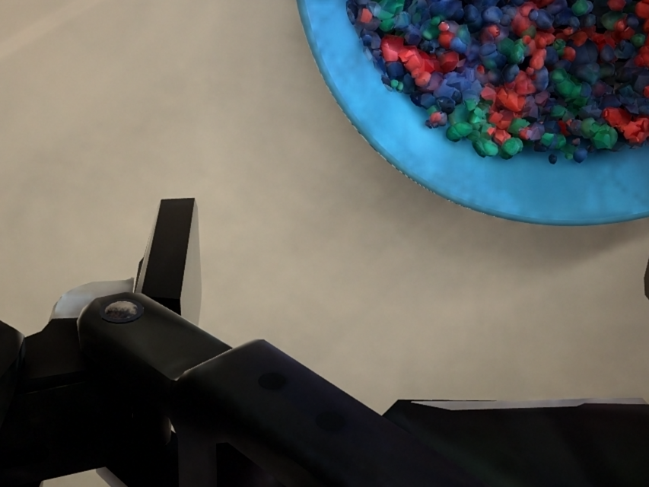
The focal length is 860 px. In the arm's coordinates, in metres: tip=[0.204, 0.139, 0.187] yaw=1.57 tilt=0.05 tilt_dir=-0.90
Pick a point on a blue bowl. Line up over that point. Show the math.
Blue bowl: at (633, 197)
Going straight down, the gripper lands at: (367, 70)
Gap right in the picture ≈ 0.084 m
Gap up in the picture ≈ -0.036 m
Picture right, in the arm's axes = (cos(yaw), sin(yaw)) = (cos(1.57), sin(1.57)) = (0.001, 1.000)
Picture up, in the arm's axes = (-sin(yaw), cos(yaw)) = (-1.000, 0.001)
Move = gap right × picture right + gap up × picture up = 0.084 × (0.001, 1.000) + (-0.036) × (-1.000, 0.001) = (0.036, 0.084) m
Target = tip + move = (0.204, 0.139) + (0.036, 0.084) = (0.240, 0.223) m
Distance to move = √(0.036² + 0.084²) = 0.091 m
Already lined up (within 0.02 m)? 0.091 ≥ 0.02, so no
